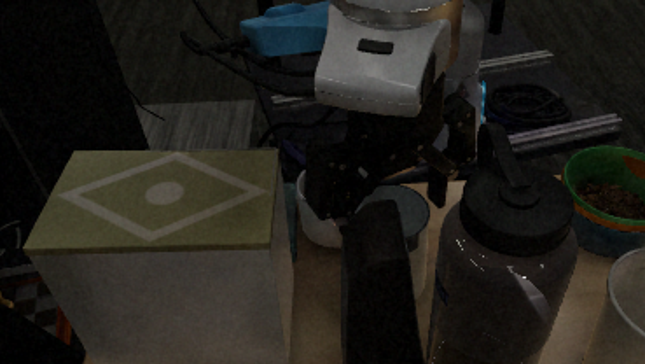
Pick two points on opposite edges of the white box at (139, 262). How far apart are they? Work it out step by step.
Physical size ~ 18.1 cm
Edges: (35, 265), (291, 260)
Size in the image = sqrt((291 - 35)**2 + (265 - 260)**2) = 256 px
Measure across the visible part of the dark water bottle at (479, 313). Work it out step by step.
Physical size ~ 8.6 cm
Edges: (431, 302), (552, 330)
Size in the image = sqrt((552 - 431)**2 + (330 - 302)**2) = 124 px
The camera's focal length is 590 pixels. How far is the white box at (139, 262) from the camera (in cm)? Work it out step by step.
Depth = focal length * physical size / size in the image = 590 * 18.1 / 256 = 41.7 cm
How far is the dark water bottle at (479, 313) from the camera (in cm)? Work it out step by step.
Depth = focal length * physical size / size in the image = 590 * 8.6 / 124 = 40.9 cm
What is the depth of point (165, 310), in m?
0.442
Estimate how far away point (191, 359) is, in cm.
48.9
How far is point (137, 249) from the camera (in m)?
0.393
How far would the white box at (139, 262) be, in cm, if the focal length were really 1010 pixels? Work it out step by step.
Depth = focal length * physical size / size in the image = 1010 * 18.1 / 256 = 71.4 cm
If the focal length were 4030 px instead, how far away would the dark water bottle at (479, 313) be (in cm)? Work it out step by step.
Depth = focal length * physical size / size in the image = 4030 * 8.6 / 124 = 279.5 cm
